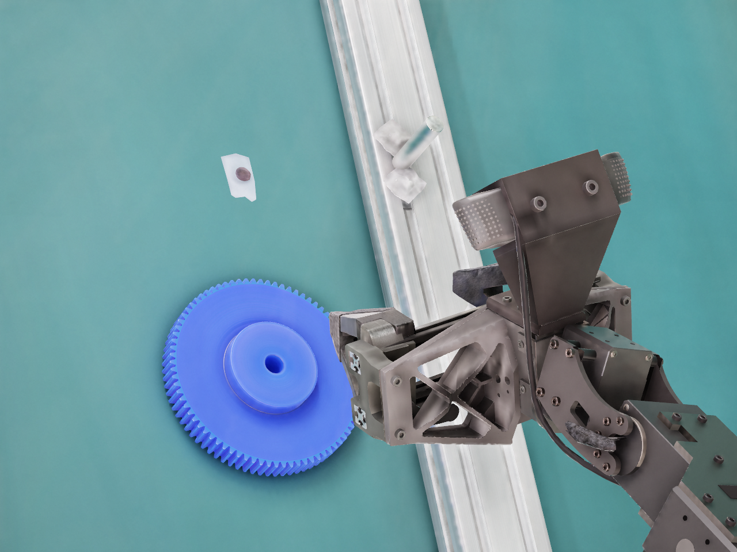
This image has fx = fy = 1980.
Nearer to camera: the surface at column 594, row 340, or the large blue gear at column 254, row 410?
The surface at column 594, row 340.
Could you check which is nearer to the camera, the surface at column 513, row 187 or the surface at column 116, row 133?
The surface at column 513, row 187.
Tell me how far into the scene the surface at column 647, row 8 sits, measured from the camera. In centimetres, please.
147.5 cm.
